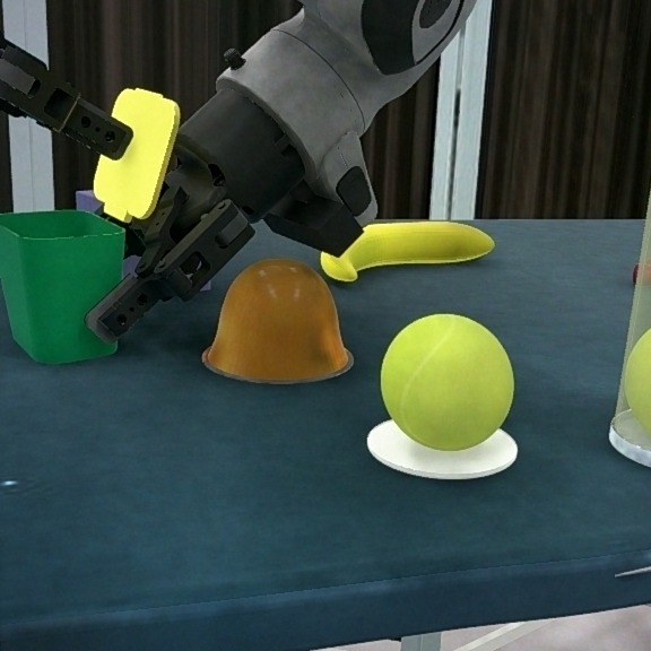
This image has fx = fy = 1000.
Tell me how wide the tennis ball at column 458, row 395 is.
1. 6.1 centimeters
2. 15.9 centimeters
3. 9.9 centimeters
1

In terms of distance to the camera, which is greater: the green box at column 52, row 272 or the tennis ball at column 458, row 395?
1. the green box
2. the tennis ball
1

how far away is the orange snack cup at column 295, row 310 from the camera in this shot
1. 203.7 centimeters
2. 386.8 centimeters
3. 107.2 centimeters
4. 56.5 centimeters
4

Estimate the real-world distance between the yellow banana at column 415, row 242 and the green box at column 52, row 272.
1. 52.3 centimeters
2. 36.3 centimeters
2

